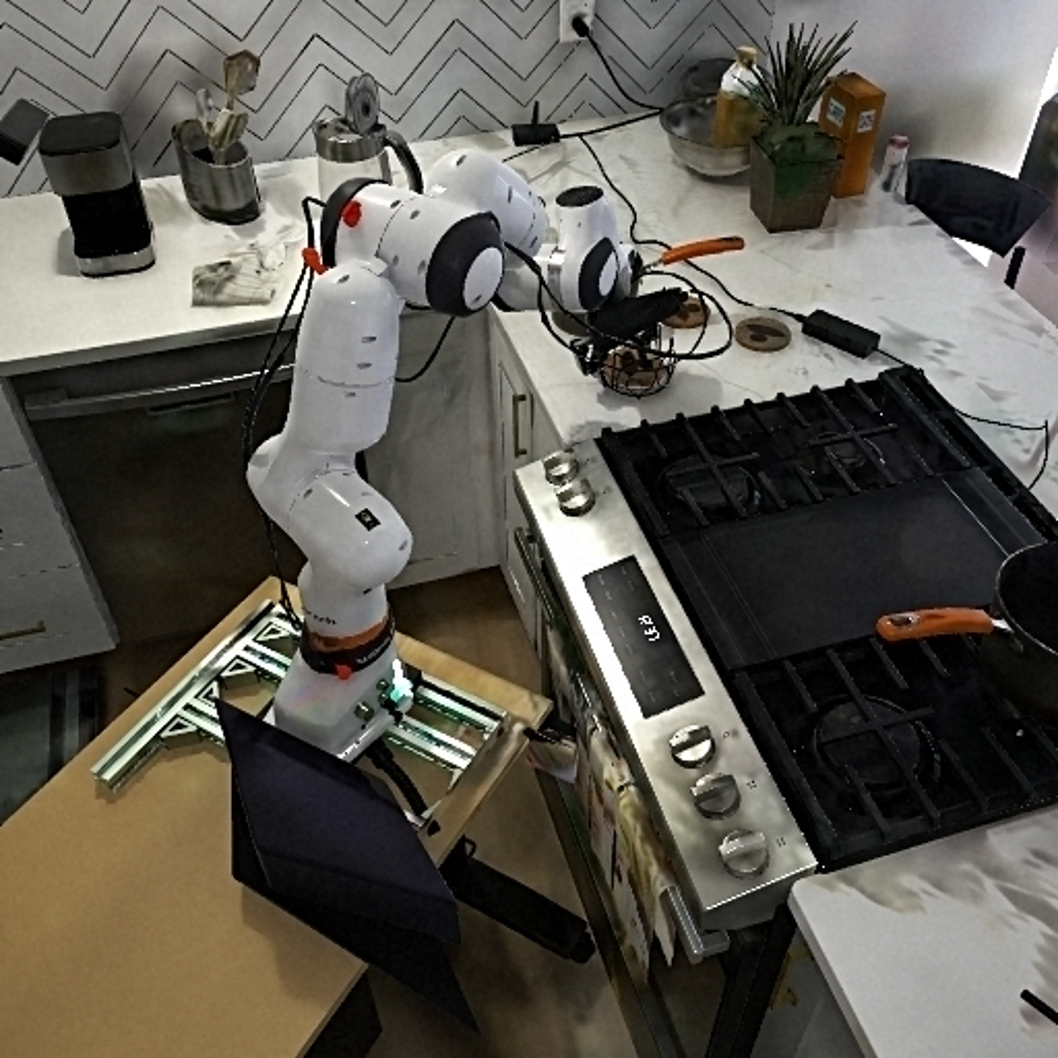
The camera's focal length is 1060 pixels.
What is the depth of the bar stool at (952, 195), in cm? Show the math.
Actual span ≈ 27.1 cm
Opposite edges: (907, 177), (1030, 226)
Span in pixels = √((1030 - 907)² + (226 - 177)²) = 132 px
Distance from the camera = focal length × actual span / span in pixels = 1060 × 27.1 / 132 = 217.6 cm
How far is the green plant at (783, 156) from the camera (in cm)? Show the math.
Actual span ≈ 35.7 cm
Opposite edges: (777, 233), (795, 37)
Span in pixels = √((795 - 777)² + (233 - 37)²) = 197 px
Distance from the camera = focal length × actual span / span in pixels = 1060 × 35.7 / 197 = 192.1 cm
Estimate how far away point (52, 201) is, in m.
2.267
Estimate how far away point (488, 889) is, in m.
1.971
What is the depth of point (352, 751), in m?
1.413
